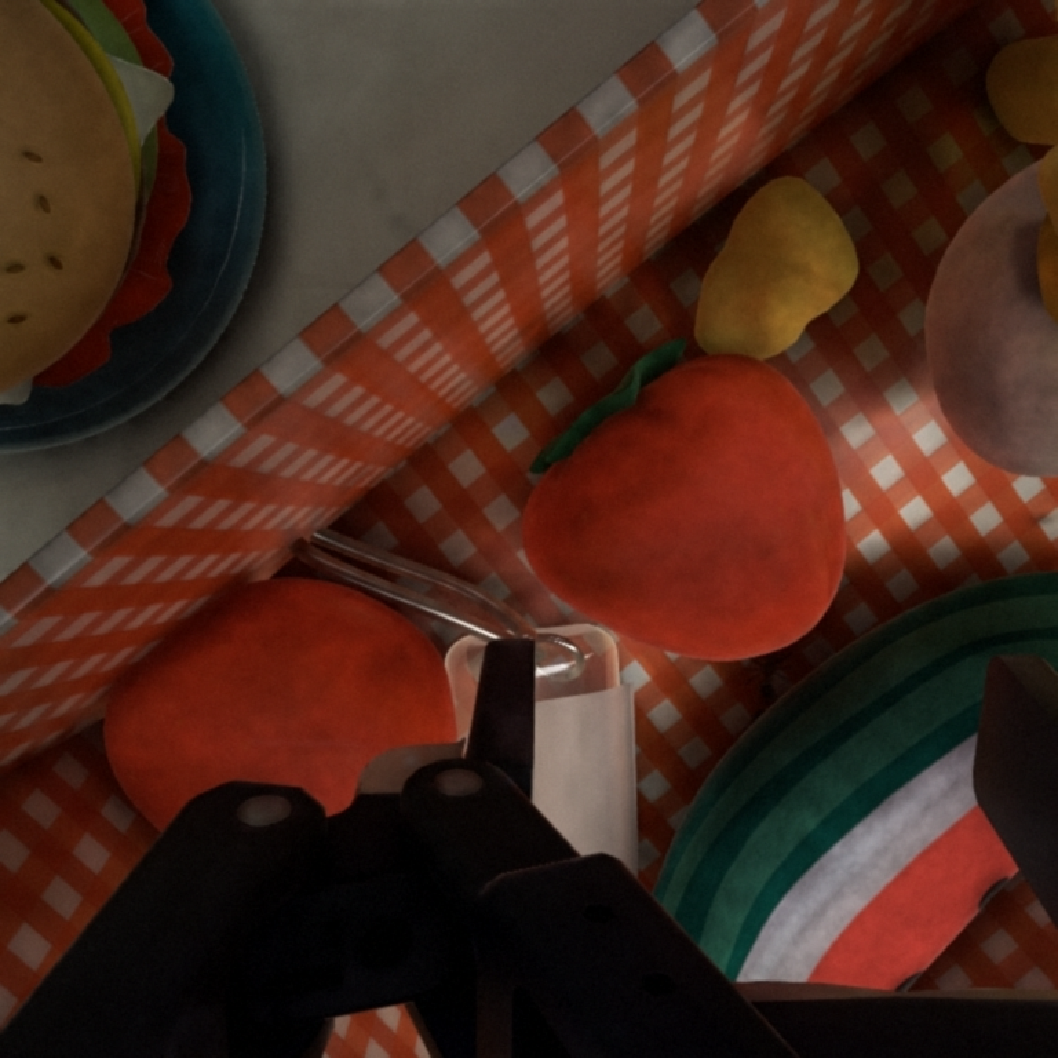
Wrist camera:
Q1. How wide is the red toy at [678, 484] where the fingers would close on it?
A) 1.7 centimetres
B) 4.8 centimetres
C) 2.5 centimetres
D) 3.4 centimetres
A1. B

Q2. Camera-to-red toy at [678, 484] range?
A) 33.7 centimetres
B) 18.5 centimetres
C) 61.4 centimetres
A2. B

